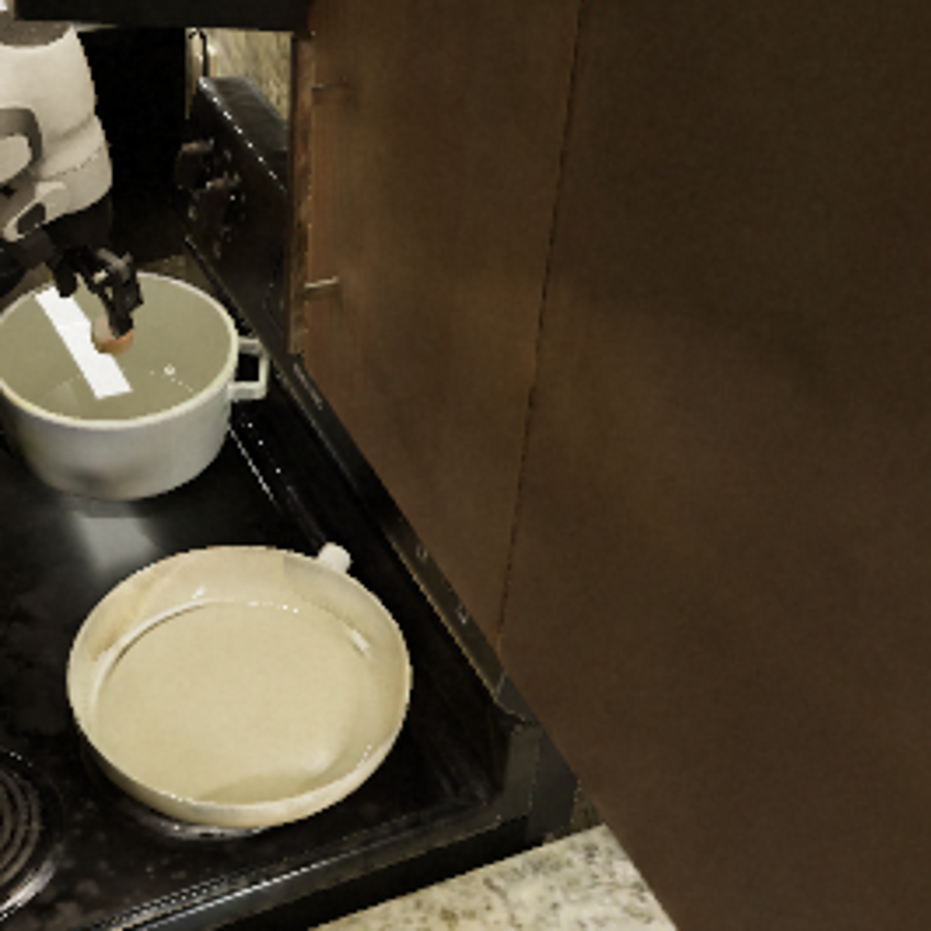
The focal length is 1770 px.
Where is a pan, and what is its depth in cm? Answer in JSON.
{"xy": [260, 701], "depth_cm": 151.9}
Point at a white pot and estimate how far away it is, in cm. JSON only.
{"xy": [173, 449], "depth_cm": 169.3}
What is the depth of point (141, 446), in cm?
167.1
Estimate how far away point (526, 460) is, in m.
0.81
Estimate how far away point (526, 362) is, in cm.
79.6
